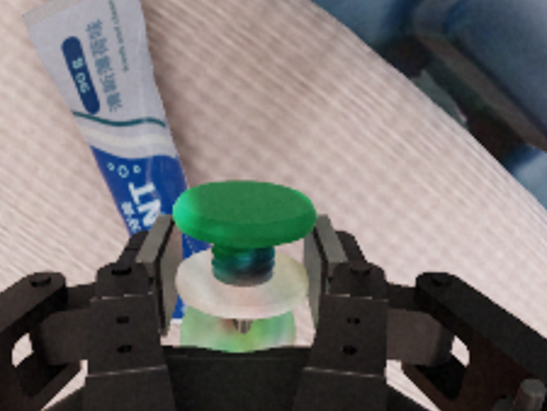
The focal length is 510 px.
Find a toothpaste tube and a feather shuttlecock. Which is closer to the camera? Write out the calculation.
Toothpaste tube: at (105, 52), depth ≈ 20.4 cm
Feather shuttlecock: at (256, 278), depth ≈ 14.2 cm
Compare the depths: 14.2 < 20.4
Closer: feather shuttlecock
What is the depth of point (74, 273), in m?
0.274
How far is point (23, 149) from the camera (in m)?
0.247
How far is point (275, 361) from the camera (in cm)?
8.5
